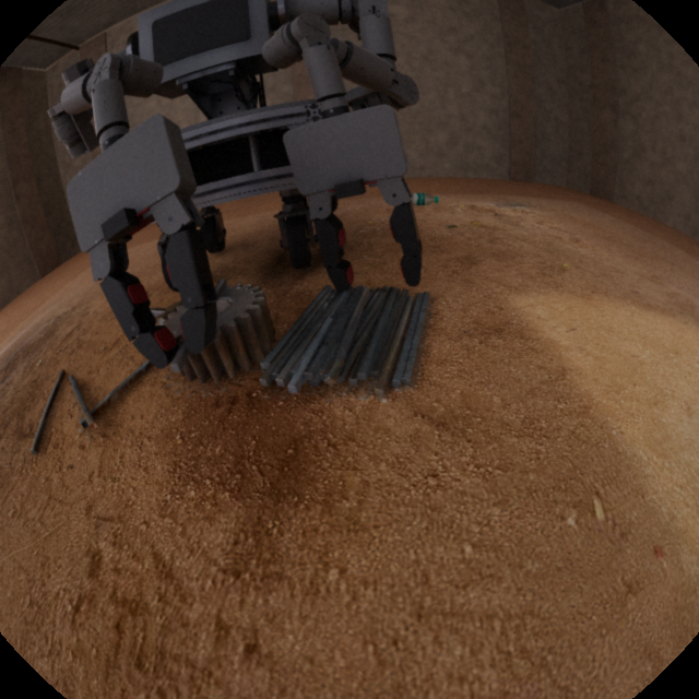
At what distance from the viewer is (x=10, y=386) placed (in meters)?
0.46

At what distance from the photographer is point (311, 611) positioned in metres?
0.18

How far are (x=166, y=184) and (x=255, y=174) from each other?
1.057ft

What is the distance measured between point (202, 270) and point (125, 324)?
12.9cm

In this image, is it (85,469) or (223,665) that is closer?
(223,665)

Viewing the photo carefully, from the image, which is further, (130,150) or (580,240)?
(580,240)

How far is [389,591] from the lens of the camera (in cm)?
19.1

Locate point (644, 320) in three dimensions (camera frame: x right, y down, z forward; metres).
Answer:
(0.625, -0.061, 0.442)

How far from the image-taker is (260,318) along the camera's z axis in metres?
0.44

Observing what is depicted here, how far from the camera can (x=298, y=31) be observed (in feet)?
0.88

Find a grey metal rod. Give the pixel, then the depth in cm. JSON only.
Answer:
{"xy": [45, 421], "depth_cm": 36.3}

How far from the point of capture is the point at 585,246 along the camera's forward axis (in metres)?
0.86

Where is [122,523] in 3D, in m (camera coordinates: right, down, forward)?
(-0.250, 0.192, 0.239)

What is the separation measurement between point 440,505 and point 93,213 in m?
0.51

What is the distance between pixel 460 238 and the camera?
87.5cm

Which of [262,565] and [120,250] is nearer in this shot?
[262,565]

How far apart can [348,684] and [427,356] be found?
1.303 ft

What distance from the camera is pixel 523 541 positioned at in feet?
0.66
